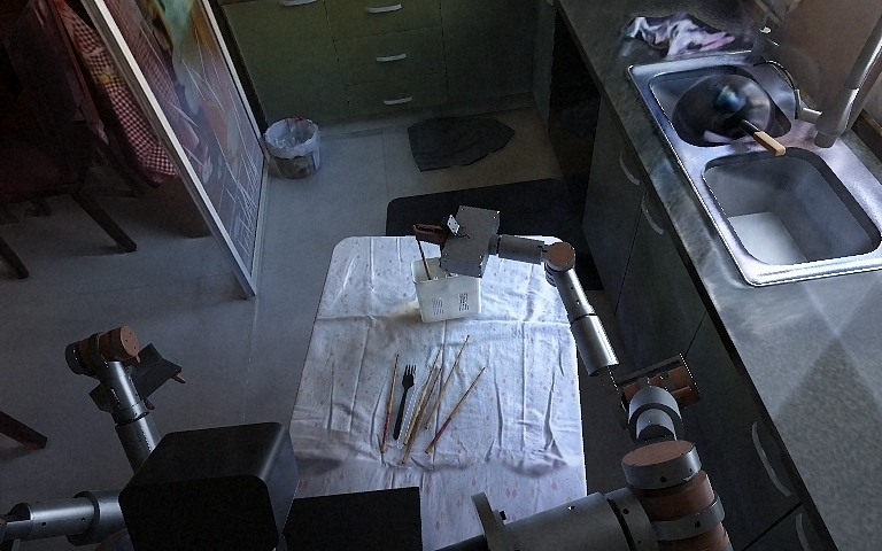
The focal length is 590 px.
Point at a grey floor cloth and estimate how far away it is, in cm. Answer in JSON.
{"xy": [436, 140], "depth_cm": 297.7}
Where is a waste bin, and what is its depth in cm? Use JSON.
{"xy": [283, 141], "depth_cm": 291.0}
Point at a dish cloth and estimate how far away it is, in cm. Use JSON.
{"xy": [675, 30], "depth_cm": 191.4}
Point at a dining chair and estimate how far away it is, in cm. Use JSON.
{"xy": [57, 72], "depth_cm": 224.1}
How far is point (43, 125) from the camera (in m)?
2.128
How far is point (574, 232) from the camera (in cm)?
252.6
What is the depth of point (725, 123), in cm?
163.9
